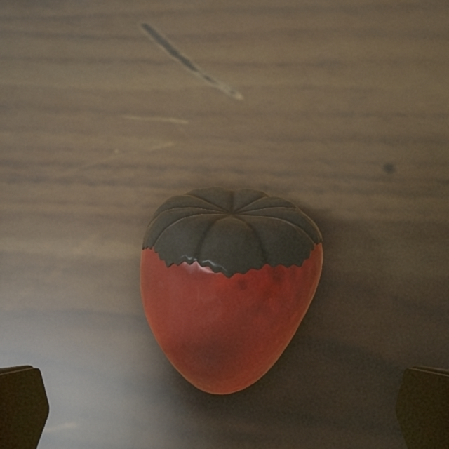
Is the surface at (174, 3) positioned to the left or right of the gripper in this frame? Left.
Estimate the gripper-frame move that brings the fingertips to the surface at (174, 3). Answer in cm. Left by 1.5 centimetres / up by 5.3 centimetres / forward by 10.1 centimetres.
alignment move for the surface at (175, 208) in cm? Left by 1.0 centimetres / up by 2.2 centimetres.
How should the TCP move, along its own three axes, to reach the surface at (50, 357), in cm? Left by 4.4 centimetres / down by 2.2 centimetres / forward by 2.9 centimetres.
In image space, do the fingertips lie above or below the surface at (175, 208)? Below.
